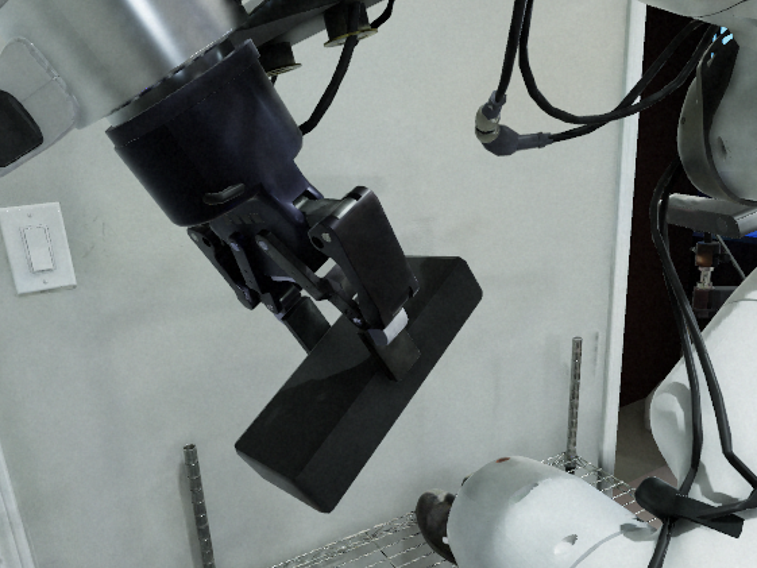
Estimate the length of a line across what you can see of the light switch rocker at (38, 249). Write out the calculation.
Real size ≈ 5.9 cm
Endpoints: (33, 228), (43, 269)
Size in pixels = √((43 − 33)² + (269 − 228)²) = 42 px
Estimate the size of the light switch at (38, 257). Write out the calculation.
Real size ≈ 12.2 cm
Endpoints: (27, 205), (45, 289)
Size in pixels = √((45 − 27)² + (289 − 205)²) = 86 px
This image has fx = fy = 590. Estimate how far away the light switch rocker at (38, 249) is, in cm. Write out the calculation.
Distance from the camera = focal length × real size / size in pixels = 590 × 5.9 / 42 = 82.9 cm
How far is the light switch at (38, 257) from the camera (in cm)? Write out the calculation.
Distance from the camera = focal length × real size / size in pixels = 590 × 12.2 / 86 = 83.7 cm
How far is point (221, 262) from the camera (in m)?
0.338
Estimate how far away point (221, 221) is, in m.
0.298
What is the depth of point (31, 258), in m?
0.832
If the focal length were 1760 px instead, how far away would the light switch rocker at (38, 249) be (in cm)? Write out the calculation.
Distance from the camera = focal length × real size / size in pixels = 1760 × 5.9 / 42 = 247.2 cm
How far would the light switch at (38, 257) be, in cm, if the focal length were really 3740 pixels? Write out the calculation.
Distance from the camera = focal length × real size / size in pixels = 3740 × 12.2 / 86 = 530.6 cm
